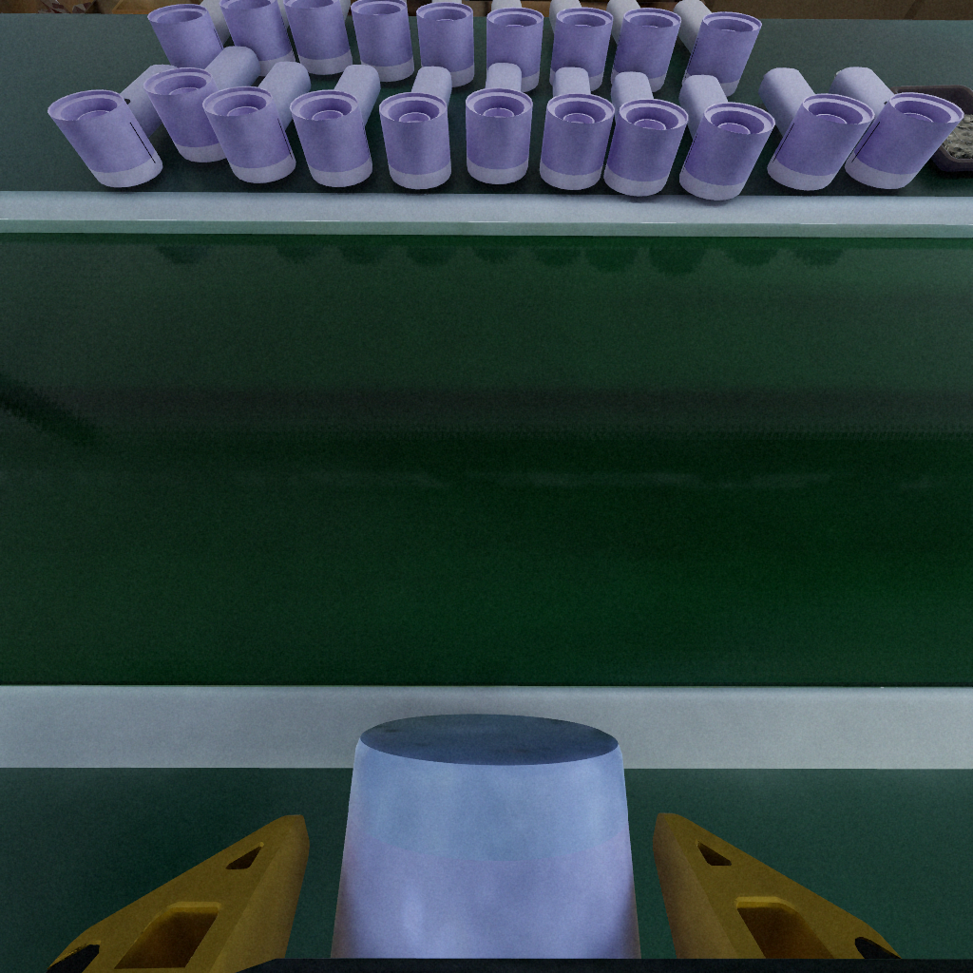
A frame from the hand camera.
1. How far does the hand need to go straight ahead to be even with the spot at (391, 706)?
11.0 cm from the fingertips.
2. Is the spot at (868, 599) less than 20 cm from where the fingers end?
No.
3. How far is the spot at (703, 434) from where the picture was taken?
Estimated at 31.5 cm.
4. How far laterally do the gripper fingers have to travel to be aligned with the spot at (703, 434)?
Roughly 17.2 cm right.
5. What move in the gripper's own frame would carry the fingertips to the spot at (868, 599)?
It's 25.6 cm right, 5.6 cm down and 16.3 cm forward.
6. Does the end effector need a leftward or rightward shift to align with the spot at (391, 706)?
The spot at (391, 706)? left.
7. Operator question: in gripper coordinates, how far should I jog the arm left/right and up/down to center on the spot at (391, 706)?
To center the spot at (391, 706) on the tool axis, the gripper moves 5.3 cm left and 9.1 cm down.
